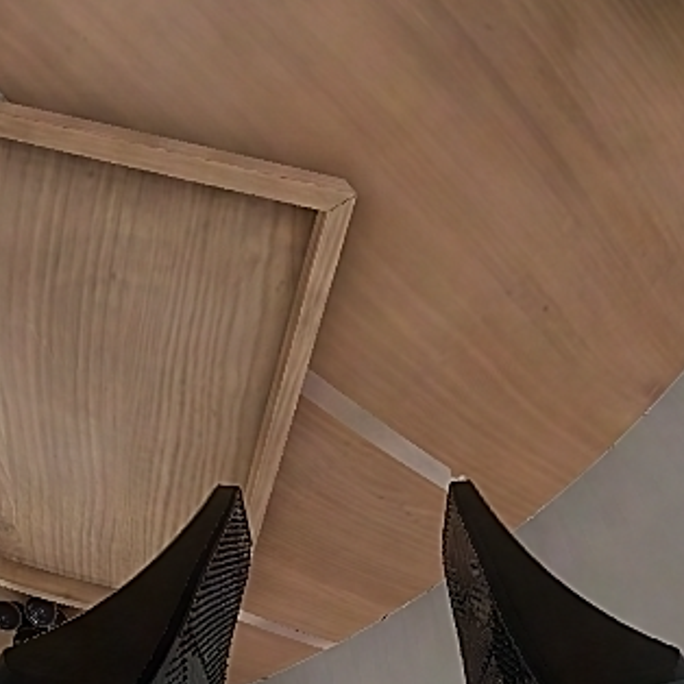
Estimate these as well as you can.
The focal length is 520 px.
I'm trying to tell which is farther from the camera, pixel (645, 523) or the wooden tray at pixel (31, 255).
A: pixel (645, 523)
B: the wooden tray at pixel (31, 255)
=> A
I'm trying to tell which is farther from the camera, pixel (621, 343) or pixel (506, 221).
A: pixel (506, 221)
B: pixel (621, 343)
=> B
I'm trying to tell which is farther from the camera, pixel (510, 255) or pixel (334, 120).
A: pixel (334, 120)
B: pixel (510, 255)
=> B
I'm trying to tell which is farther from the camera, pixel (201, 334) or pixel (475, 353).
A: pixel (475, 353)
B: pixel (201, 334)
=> A
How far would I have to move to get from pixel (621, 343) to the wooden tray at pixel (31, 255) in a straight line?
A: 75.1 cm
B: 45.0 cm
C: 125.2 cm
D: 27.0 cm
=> D
